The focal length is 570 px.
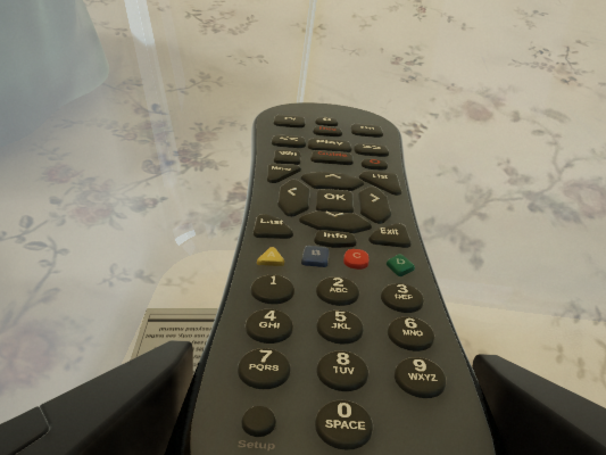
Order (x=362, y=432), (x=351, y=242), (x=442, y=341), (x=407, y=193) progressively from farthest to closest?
(x=407, y=193) → (x=351, y=242) → (x=442, y=341) → (x=362, y=432)

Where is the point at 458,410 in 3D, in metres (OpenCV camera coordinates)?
(0.024, 0.028, 0.087)

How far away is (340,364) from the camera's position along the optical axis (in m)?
0.092

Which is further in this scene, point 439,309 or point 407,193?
point 407,193

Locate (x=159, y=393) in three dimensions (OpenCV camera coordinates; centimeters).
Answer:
(-2.1, 2.4, 8.4)

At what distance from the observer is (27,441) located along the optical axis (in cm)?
6.2

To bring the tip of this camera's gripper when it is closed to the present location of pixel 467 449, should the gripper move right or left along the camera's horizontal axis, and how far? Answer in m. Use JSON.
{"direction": "right", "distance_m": 0.020}

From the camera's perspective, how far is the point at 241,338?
98 millimetres

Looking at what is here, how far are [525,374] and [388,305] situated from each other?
2.8cm

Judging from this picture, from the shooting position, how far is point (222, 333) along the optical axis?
0.099 m

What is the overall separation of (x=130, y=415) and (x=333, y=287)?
4.8cm

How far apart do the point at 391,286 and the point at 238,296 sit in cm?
3.0

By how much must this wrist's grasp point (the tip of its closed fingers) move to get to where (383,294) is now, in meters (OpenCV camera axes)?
(0.012, -0.015, 0.003)

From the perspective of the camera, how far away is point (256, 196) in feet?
0.478

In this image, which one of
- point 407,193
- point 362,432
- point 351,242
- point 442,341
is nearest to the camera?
point 362,432

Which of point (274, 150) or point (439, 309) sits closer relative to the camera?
point (439, 309)

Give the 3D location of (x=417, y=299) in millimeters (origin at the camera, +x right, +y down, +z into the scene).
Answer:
(22, 14, 110)

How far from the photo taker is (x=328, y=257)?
12.1 centimetres

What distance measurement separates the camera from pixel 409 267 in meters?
0.120

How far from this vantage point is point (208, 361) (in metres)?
0.093

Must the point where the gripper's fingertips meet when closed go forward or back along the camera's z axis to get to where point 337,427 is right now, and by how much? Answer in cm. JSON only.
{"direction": "back", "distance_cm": 2.6}

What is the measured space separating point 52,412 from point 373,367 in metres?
0.049

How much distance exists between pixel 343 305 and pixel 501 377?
3.1cm

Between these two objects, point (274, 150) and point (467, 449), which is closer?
point (467, 449)

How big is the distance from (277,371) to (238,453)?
0.015 m

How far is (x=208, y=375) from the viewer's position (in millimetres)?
90

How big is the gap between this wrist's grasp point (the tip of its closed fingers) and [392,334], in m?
0.017
